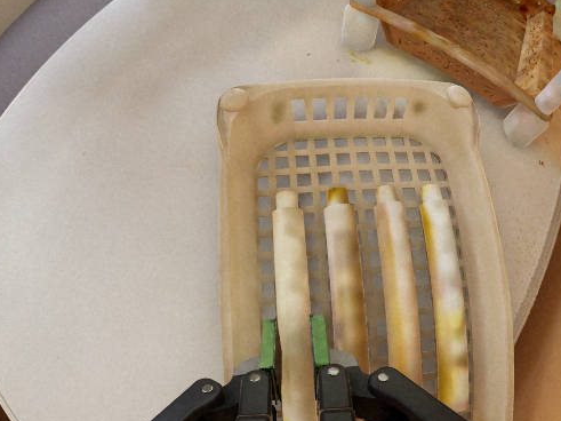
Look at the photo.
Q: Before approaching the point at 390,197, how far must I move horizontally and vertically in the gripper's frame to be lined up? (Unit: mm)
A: 59 millimeters right; 61 millimeters up.
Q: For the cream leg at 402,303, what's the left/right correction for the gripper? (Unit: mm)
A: 61 millimeters right.
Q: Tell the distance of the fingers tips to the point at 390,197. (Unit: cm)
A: About 10.0 centimeters.
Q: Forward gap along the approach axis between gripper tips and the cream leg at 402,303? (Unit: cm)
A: About 1.1 centimeters.
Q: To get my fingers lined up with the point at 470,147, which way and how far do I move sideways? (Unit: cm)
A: 12.2 centimeters right.
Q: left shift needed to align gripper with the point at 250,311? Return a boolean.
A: True
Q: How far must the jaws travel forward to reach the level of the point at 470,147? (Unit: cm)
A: About 6.5 centimeters.
